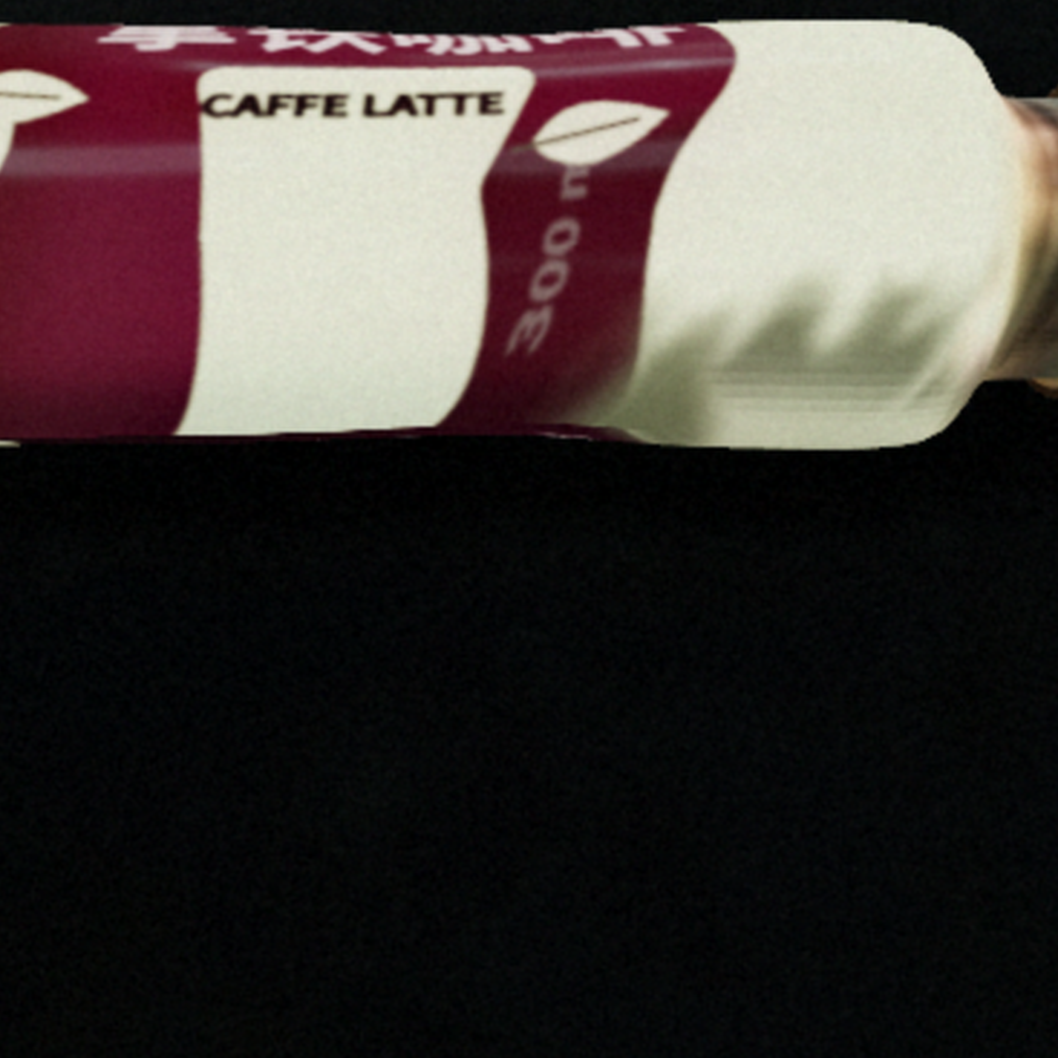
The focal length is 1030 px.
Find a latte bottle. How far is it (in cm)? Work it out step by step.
Location: (33, 275)
Endpoints: (438, 34), (438, 435)
Span in pixels = 435 - 34 = 401 px
Physical span: about 4.8 cm
Distance = focal length * physical span / span in pixels = 1030 * 4.8 / 401 = 12.3 cm
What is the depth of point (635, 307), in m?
0.112
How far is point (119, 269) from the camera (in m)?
0.113
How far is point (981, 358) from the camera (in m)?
0.115
